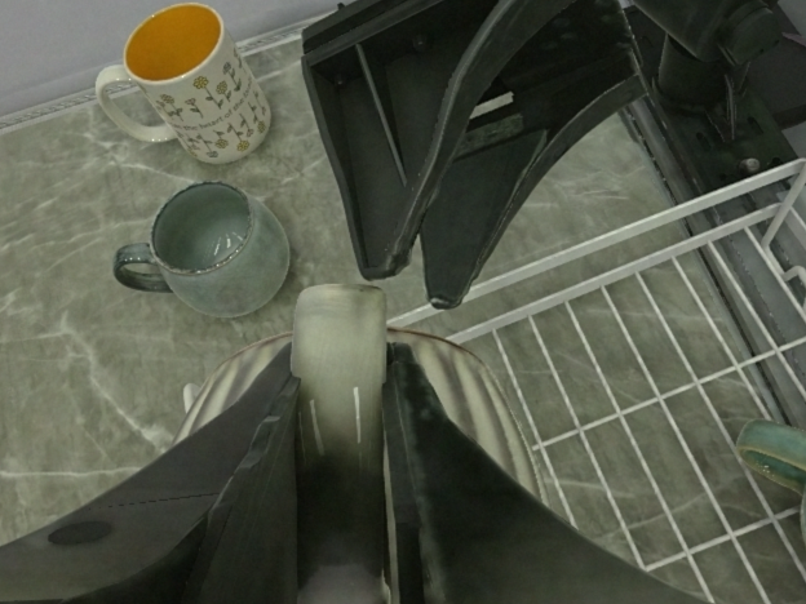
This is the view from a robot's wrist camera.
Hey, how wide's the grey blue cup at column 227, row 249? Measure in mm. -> 107
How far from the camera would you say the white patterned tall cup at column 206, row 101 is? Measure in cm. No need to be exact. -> 57
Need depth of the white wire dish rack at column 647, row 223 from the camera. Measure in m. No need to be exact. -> 0.42
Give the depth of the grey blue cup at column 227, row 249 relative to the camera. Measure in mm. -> 598
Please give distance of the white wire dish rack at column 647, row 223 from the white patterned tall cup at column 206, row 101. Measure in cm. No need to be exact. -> 36
